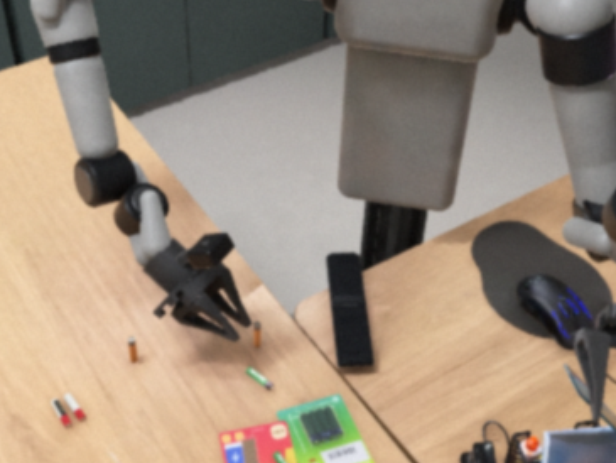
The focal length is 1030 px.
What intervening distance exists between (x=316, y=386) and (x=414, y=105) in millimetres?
387

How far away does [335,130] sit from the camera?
2.88m

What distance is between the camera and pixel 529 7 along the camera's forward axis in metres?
1.19

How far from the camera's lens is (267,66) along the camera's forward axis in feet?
10.10

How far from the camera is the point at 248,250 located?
8.349ft

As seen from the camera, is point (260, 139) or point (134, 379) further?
point (260, 139)

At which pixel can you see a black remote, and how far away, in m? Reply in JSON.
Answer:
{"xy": [348, 296], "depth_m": 1.434}

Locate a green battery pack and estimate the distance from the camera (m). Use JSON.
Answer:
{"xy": [326, 460], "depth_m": 1.267}

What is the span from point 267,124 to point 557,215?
1.42 metres

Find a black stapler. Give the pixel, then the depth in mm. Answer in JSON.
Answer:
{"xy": [475, 462], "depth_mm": 1211}

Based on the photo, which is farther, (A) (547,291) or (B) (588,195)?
(A) (547,291)

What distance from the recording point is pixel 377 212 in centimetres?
165.4

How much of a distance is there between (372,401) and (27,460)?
1.419 feet

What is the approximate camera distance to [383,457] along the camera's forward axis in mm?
1276

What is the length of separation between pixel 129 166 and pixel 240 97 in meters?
1.71

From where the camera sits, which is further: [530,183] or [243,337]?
[530,183]

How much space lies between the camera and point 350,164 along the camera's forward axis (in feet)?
4.73

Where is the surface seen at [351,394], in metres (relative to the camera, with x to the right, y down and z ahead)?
(0.057, 0.211, 1.341)

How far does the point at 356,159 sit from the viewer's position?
143.3 centimetres

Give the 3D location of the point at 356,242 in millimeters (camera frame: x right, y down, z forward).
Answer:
(122, 27, 2577)
